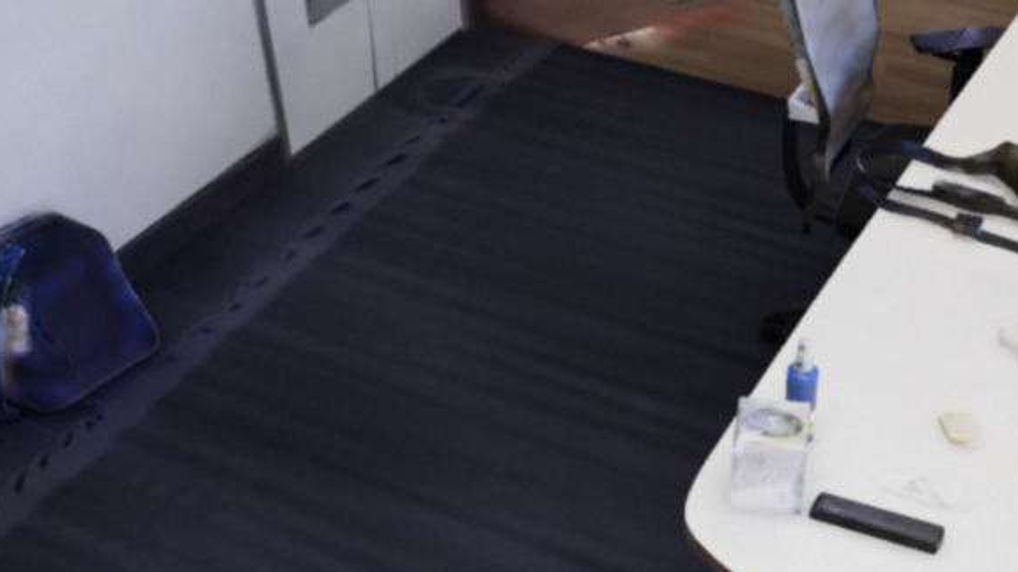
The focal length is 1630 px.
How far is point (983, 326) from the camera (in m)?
2.857
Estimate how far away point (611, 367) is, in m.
4.002
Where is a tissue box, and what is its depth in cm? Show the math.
Location: (778, 432)
Endpoints: (764, 511), (774, 400)
Span in the image = sqrt((774 - 764)**2 + (511 - 400)**2) = 111 px
True span ~ 17.0 cm
Distance from the camera = focal length * true span / span in the image = 1630 * 17.0 / 111 = 249.6 cm
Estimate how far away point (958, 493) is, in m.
2.534
